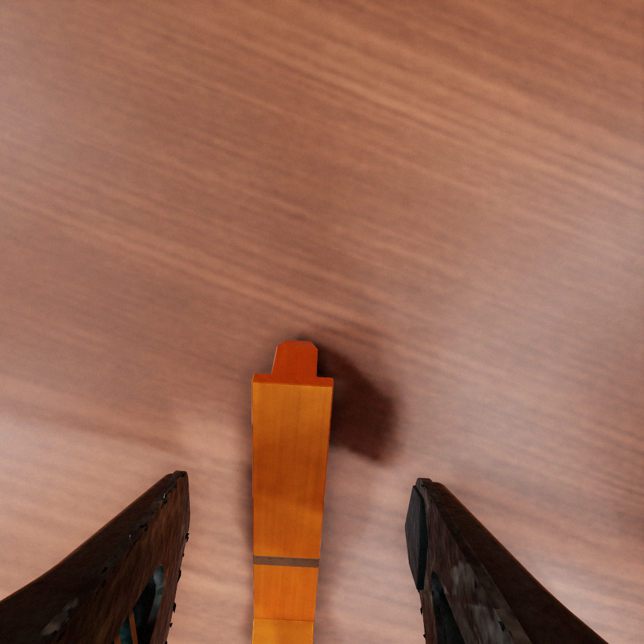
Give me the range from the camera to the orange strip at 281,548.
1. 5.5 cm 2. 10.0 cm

2. 10.0 cm

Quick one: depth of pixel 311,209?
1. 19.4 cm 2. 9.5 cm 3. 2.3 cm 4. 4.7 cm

2. 9.5 cm

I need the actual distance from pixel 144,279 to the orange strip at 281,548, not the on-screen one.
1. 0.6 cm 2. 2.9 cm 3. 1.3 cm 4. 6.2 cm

4. 6.2 cm

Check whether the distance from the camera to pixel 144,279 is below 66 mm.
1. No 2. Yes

1. No

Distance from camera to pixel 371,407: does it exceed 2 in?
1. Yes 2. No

1. Yes

